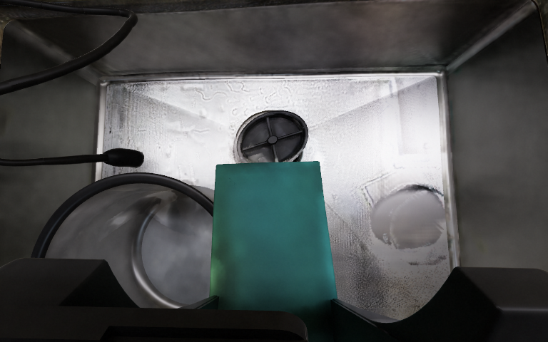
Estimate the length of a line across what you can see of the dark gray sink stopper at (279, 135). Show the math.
Actual size ≈ 9.6 cm
Edge pixels: (238, 137), (308, 135)
Size in pixels = √((308 − 238)² + (137 − 135)²) = 70 px
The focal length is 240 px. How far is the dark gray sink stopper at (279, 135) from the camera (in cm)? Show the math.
Depth = focal length × actual size / size in pixels = 240 × 9.6 / 70 = 32.9 cm
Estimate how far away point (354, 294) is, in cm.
33.4
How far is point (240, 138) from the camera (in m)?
0.33
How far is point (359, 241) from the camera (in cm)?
34.4
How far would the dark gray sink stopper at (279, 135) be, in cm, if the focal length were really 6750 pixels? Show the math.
Depth = focal length × actual size / size in pixels = 6750 × 9.6 / 70 = 925.7 cm
